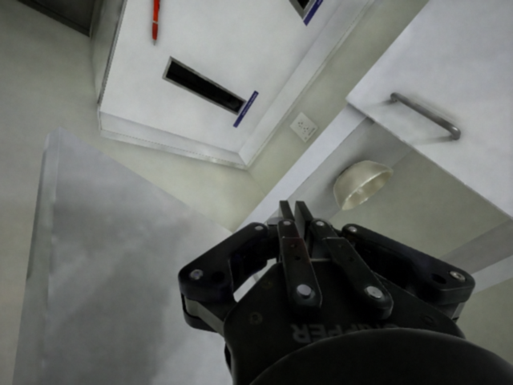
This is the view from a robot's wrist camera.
Question: Where do I need to move, side to side and up and down, to be pointing at the point at (381, 66)?
A) 18.5 centimetres right and 15.5 centimetres down
B) 18.5 centimetres left and 15.5 centimetres up
C) 18.5 centimetres right and 15.5 centimetres up
D) 18.5 centimetres left and 15.5 centimetres down
Answer: C

Question: Would you say the cream bowl at (364, 187) is less than 30 centimetres from the gripper's fingertips?
A) No
B) Yes
Answer: A

Question: Do we move right or left to line up with the point at (399, 134)?
A) left
B) right
Answer: B

Question: How do I reposition the tool tip sideways and up or down so it's aimed at the point at (489, 99)?
A) 26.6 centimetres right and 9.6 centimetres down
B) 26.6 centimetres right and 9.6 centimetres up
C) 26.6 centimetres left and 9.6 centimetres up
D) 26.6 centimetres left and 9.6 centimetres down
Answer: B

